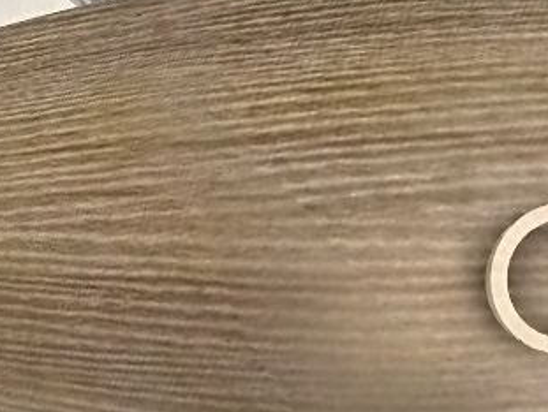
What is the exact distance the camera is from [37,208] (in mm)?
198

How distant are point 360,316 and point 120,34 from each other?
135 millimetres

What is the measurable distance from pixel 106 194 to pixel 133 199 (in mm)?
11

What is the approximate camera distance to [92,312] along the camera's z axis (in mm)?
185

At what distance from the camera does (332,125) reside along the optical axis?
0.171 metres

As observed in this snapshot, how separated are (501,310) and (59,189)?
15.7 centimetres

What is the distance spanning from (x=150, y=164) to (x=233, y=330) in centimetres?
6.2

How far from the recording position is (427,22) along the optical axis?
6.58 inches

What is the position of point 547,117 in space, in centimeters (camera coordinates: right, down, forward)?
(8.2, -2.8, 15.2)

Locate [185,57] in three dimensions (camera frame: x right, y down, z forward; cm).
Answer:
(-3.2, -5.2, 18.9)

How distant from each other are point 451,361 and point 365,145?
2.77 inches

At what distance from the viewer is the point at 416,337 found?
6.06 inches

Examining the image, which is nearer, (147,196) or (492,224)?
(492,224)

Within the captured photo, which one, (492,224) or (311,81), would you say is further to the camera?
(311,81)

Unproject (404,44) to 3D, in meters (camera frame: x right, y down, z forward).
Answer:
(0.041, -0.052, 0.168)

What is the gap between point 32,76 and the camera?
0.209m

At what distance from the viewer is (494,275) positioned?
137 millimetres

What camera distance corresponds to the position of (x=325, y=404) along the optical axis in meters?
0.159

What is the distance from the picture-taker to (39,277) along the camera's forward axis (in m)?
0.194
